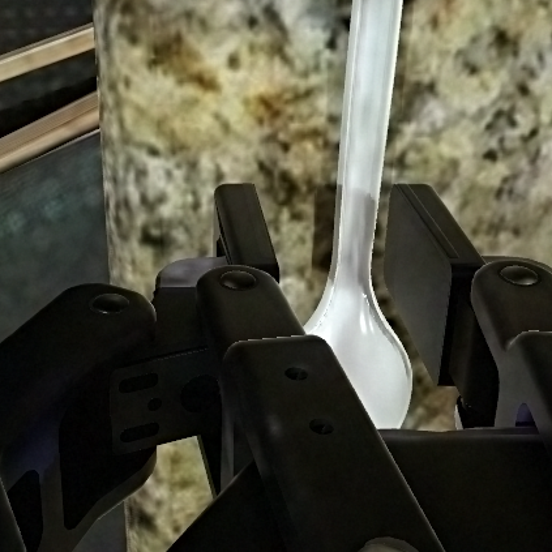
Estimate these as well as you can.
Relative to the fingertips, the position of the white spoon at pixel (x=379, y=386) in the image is lower.
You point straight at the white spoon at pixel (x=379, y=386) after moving 2.0 cm right and 4.8 cm down.
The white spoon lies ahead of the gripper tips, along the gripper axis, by 1.7 cm.
